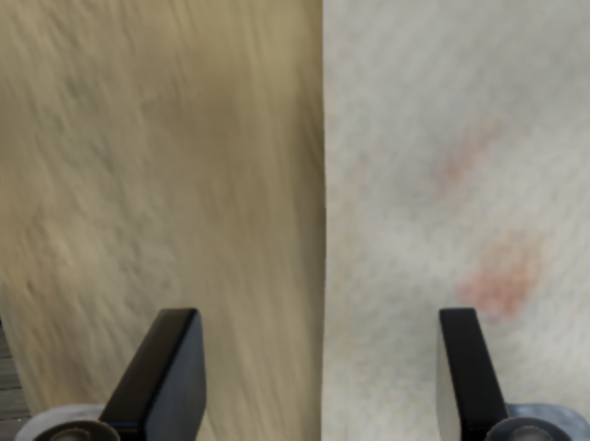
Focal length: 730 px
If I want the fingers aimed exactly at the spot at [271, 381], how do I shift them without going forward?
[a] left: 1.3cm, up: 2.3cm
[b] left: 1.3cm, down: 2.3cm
b
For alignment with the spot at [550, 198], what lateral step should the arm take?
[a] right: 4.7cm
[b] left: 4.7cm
a
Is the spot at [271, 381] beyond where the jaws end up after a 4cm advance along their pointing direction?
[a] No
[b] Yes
a
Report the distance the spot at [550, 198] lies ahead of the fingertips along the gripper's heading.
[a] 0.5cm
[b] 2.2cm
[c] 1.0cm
b
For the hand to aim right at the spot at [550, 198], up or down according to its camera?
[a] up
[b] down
a
